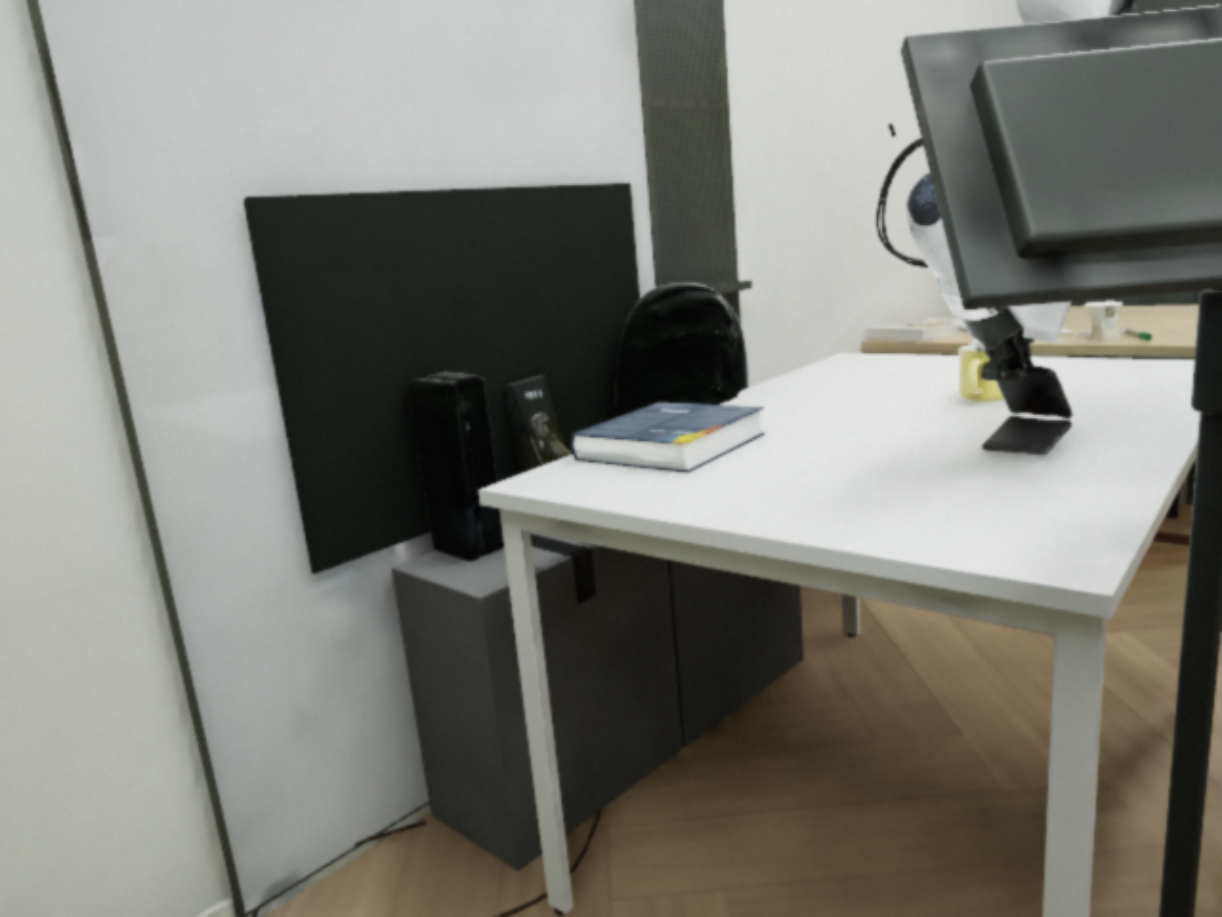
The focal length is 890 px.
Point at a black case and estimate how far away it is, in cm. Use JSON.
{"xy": [447, 467], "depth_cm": 154.7}
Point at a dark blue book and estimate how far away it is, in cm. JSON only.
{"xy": [667, 423], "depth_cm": 136.9}
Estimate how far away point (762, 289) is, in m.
2.379
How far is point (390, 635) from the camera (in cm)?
162.3
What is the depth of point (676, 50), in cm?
201.1
